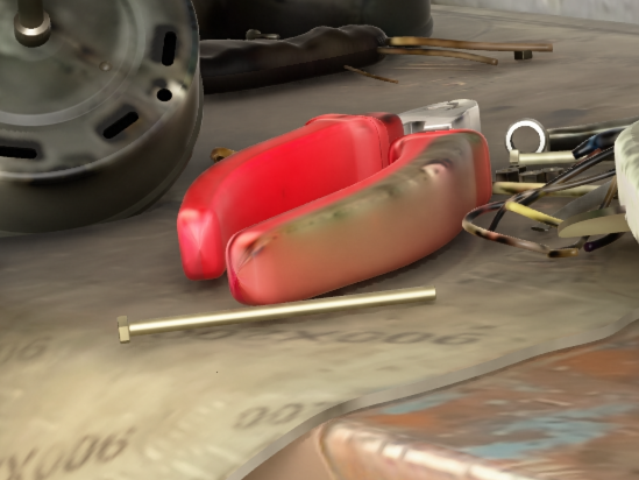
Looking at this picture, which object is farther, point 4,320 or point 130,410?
point 4,320

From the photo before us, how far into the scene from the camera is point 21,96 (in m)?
0.762

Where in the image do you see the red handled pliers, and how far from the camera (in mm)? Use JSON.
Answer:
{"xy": [420, 174], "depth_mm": 679}

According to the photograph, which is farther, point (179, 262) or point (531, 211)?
point (179, 262)

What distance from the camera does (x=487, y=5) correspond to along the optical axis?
111.5 cm

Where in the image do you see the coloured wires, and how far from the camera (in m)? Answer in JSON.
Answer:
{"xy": [595, 143], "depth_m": 0.697}

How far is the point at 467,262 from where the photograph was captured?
0.679 metres

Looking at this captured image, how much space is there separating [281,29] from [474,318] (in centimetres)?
39.3

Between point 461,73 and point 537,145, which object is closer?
point 537,145

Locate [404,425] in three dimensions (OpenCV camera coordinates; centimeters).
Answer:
(1.7, 3.7, 55.9)

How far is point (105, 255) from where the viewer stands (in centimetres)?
73.6

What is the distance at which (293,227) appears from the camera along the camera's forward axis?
0.643 m

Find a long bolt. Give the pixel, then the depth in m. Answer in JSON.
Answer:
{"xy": [396, 298], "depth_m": 0.638}

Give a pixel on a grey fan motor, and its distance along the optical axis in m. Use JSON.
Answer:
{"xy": [35, 76], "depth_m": 0.765}

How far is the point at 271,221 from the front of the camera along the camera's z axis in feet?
2.122

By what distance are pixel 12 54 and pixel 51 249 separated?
0.058 m

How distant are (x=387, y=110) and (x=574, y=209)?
0.217 meters

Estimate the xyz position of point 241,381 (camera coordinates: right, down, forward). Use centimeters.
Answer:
(-1.7, 3.0, 59.8)

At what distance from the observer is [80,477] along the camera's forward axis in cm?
60.1

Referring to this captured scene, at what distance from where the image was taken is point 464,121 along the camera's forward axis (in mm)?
787

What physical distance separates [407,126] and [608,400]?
9.22 inches
